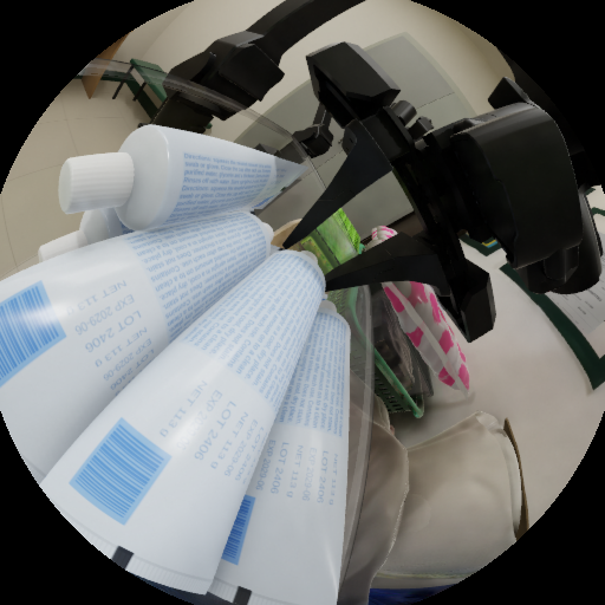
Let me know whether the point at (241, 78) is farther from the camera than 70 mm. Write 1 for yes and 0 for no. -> 1
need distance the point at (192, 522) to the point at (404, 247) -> 150 mm.
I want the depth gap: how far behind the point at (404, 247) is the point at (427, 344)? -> 104 mm.
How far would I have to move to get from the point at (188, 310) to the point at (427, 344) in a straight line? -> 238 mm.
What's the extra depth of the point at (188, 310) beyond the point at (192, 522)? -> 36 mm.
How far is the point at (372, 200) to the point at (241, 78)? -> 965 mm.
